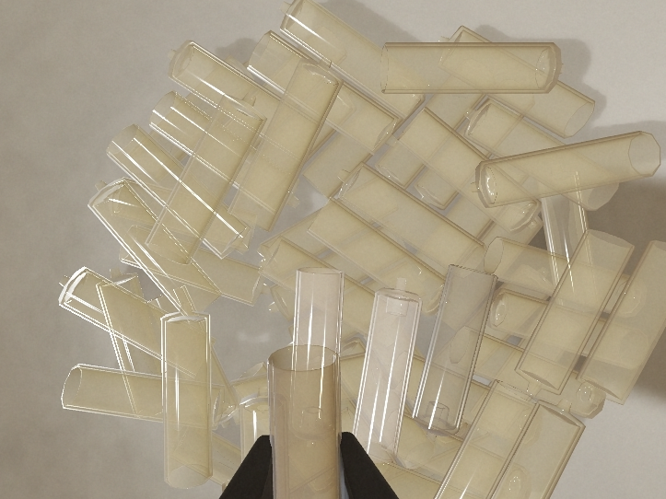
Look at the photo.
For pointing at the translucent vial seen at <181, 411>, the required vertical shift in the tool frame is down.
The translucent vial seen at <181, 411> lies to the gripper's left.
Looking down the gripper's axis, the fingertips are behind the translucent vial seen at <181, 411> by 3.2 centimeters.
